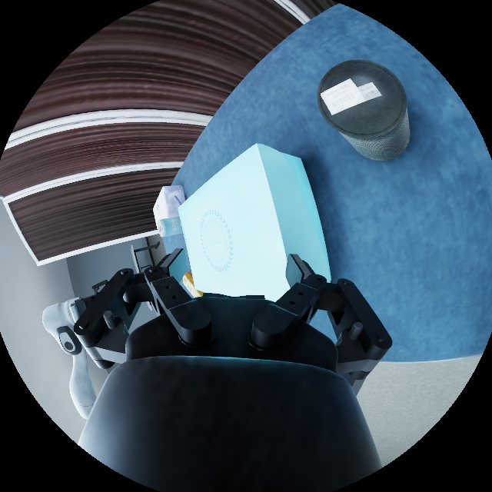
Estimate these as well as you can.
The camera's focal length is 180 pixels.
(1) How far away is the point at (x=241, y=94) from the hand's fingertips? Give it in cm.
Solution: 37 cm.
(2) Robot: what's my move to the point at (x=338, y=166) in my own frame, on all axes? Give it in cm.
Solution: Right by 14 cm; up by 9 cm; forward by 9 cm.
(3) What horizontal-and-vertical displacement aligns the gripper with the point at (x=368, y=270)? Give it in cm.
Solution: Right by 18 cm; down by 4 cm.
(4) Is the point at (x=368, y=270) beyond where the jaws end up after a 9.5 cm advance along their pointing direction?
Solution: No.
